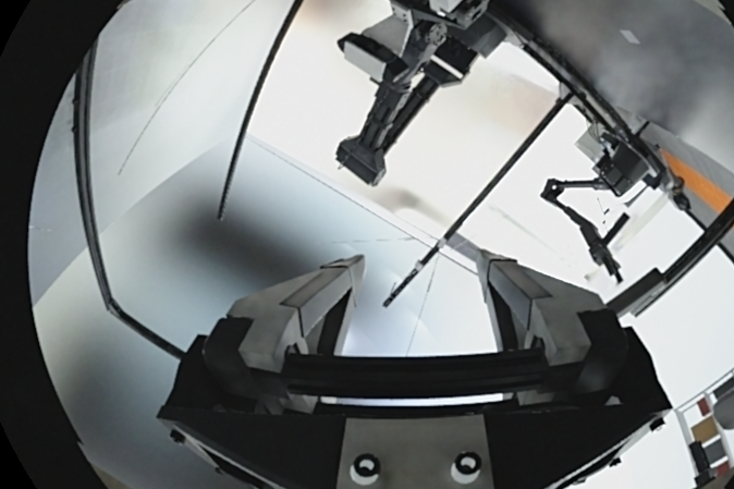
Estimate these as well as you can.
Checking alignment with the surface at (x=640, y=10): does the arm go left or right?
Right
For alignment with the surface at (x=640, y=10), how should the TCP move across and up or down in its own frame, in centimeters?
19.6 cm right; 18.1 cm up
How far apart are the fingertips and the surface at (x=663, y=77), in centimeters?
35.2 cm
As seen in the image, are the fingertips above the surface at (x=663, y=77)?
No
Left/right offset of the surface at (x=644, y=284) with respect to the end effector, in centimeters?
29.1 cm right
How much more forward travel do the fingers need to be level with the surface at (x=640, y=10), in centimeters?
10.6 cm
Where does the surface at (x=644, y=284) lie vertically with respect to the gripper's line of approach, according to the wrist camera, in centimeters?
11.9 cm down
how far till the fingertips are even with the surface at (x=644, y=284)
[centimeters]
10.7 cm
